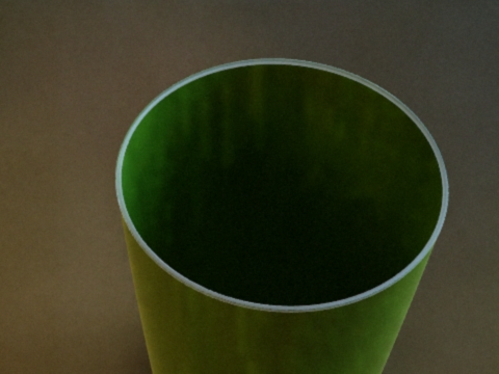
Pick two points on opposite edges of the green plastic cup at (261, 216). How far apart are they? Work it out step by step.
Real size ~ 7.8 cm
Edge pixels: (121, 216), (445, 216)
Size in the image = 445 - 121 = 324 px
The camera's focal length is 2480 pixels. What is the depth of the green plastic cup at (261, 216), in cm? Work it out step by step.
Depth = focal length * real size / size in the image = 2480 * 7.8 / 324 = 59.7 cm
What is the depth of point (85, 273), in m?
0.669
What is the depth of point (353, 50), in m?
0.727
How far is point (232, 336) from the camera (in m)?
0.568
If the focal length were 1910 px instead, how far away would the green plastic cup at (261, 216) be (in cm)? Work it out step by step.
Depth = focal length * real size / size in the image = 1910 * 7.8 / 324 = 46.0 cm
